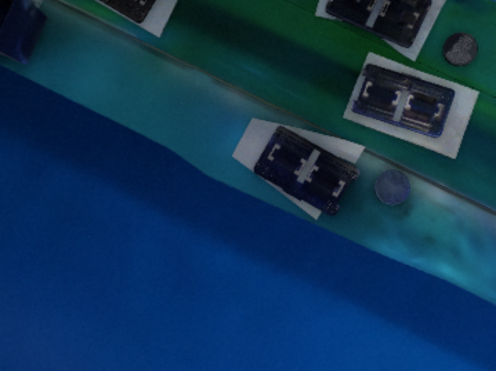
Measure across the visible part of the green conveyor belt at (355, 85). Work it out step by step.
True span ~ 30.6 cm
Edge pixels: (333, 133), (375, 42)
Apparent span = sqrt((375 - 333)**2 + (133 - 42)**2) = 100 px
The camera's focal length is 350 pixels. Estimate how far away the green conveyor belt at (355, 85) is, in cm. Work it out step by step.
Depth = focal length * true span / apparent span = 350 * 30.6 / 100 = 107.1 cm
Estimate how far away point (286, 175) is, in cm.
106.1
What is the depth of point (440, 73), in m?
1.05
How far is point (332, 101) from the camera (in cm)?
107.0
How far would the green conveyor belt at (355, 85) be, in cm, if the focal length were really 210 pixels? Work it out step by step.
Depth = focal length * true span / apparent span = 210 * 30.6 / 100 = 64.3 cm
